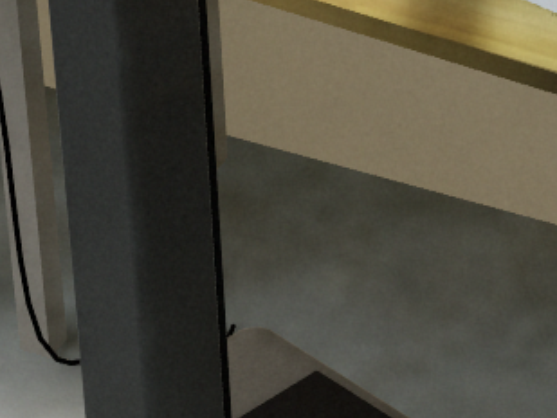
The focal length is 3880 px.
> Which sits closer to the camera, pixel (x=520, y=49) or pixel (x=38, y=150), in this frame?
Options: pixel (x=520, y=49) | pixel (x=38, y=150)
pixel (x=520, y=49)
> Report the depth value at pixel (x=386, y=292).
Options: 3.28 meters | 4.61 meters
4.61 meters
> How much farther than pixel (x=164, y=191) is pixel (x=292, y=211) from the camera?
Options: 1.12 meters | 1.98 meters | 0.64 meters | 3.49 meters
1.12 meters
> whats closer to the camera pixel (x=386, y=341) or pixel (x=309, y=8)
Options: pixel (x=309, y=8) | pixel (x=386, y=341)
pixel (x=309, y=8)
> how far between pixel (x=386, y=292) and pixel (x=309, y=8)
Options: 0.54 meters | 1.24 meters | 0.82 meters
0.82 meters
